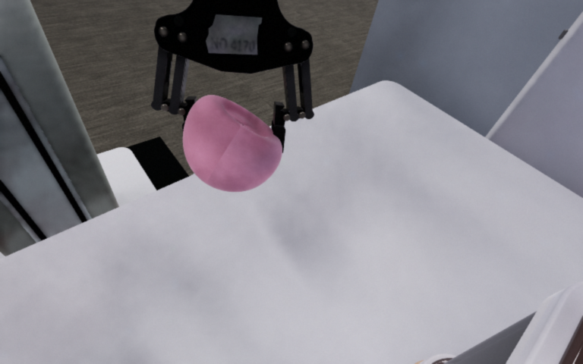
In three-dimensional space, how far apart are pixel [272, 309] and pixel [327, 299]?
approximately 0.052 m
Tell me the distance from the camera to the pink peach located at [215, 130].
approximately 0.174 m
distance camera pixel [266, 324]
approximately 0.269 m
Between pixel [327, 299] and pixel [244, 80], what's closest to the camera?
pixel [327, 299]
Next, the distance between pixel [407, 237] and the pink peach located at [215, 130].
approximately 0.262 m
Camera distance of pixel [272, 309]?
approximately 0.279 m
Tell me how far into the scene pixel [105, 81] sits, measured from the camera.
approximately 1.675 m
